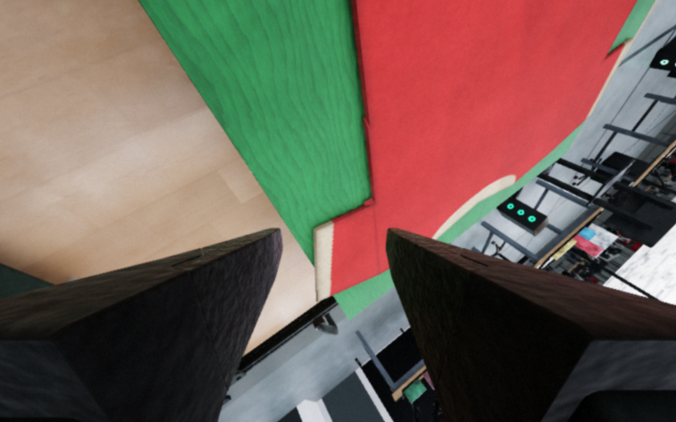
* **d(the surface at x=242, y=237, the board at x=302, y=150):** 0.070 m
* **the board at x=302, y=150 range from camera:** 0.134 m
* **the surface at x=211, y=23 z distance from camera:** 0.085 m
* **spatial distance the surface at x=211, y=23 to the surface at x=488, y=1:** 0.146 m
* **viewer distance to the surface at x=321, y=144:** 0.139 m
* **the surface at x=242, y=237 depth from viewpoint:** 0.079 m
